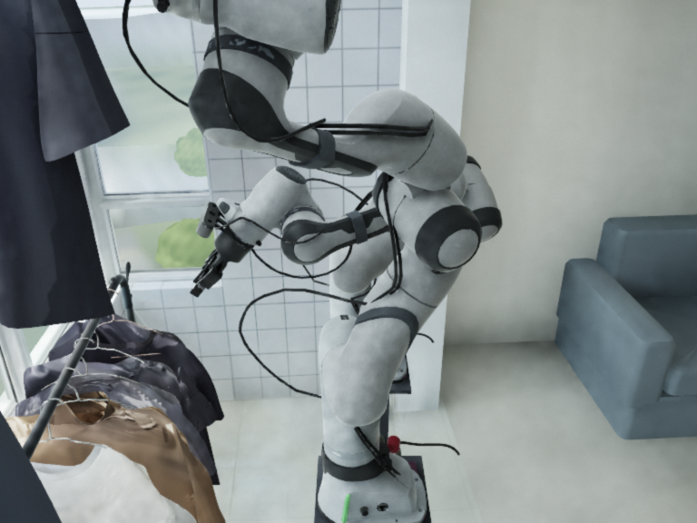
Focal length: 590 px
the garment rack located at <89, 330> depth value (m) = 1.4
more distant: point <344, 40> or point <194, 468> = point <344, 40>
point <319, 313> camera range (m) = 3.0
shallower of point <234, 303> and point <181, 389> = point <181, 389>
